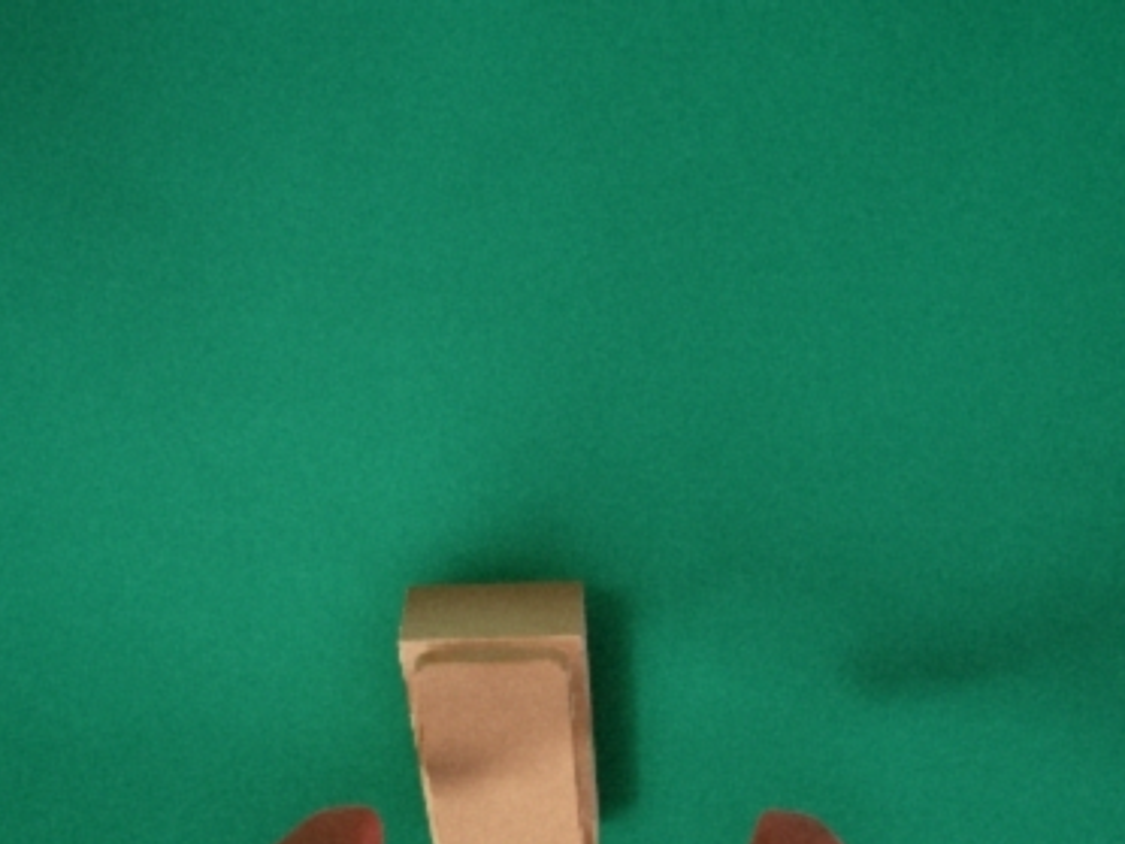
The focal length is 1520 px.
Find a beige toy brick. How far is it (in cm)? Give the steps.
Position in the image: (512, 815)
Edge pixels: (414, 739), (592, 727)
Apparent span = sqrt((592 - 414)^2 + (739 - 727)^2) = 178 px
True span: about 1.6 cm
Depth = focal length * true span / apparent span = 1520 * 1.6 / 178 = 13.7 cm
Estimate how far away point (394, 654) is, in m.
0.142
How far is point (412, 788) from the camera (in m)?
0.153
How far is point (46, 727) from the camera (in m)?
0.147
